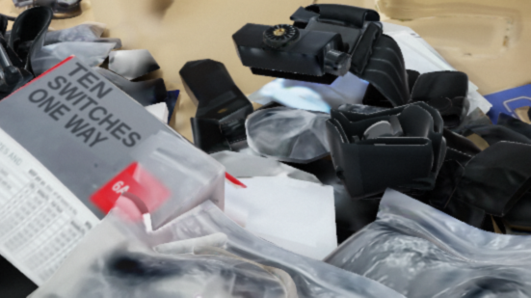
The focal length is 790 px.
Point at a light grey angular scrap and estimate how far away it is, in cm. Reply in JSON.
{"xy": [124, 64], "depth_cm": 58.8}
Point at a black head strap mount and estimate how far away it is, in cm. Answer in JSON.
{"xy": [308, 55], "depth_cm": 45.3}
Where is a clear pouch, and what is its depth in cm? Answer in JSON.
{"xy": [269, 134], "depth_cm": 45.6}
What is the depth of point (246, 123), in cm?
46.9
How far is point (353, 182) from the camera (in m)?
0.398
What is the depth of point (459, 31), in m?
0.564
